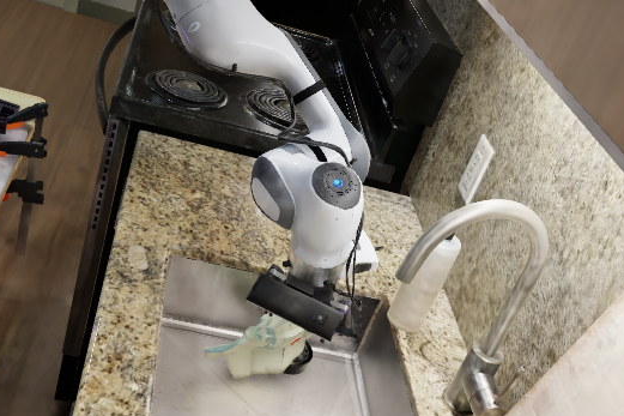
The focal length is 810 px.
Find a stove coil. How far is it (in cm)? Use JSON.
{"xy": [193, 92], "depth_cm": 174.1}
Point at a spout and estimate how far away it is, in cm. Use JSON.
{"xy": [538, 242], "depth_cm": 106.1}
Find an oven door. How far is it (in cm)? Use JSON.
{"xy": [79, 321], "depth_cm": 193.1}
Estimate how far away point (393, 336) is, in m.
1.352
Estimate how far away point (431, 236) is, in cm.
100.0
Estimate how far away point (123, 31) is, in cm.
213.8
